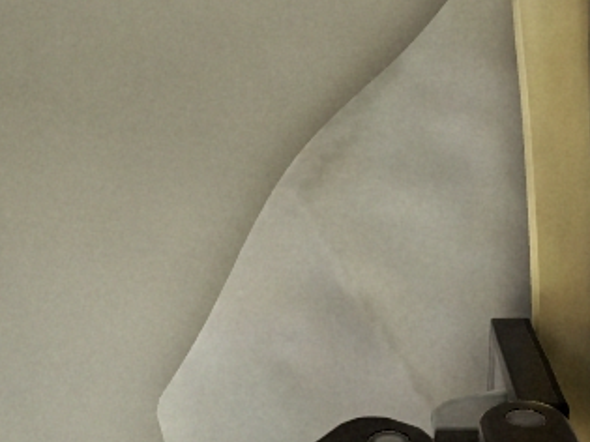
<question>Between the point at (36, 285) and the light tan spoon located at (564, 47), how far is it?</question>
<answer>roughly 4.2 inches</answer>
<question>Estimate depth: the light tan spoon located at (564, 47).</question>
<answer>Close to 6.6 inches.</answer>
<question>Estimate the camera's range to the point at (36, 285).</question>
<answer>About 7.2 inches.</answer>
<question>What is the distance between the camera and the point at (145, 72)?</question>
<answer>7.2 inches from the camera.</answer>
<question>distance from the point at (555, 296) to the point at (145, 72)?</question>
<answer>About 3.4 inches apart.</answer>
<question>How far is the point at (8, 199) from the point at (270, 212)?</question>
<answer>I get 2.0 inches.</answer>
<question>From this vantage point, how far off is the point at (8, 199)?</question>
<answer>Somewhere near 7.3 inches.</answer>
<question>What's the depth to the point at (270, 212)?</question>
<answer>6.9 inches or so.</answer>
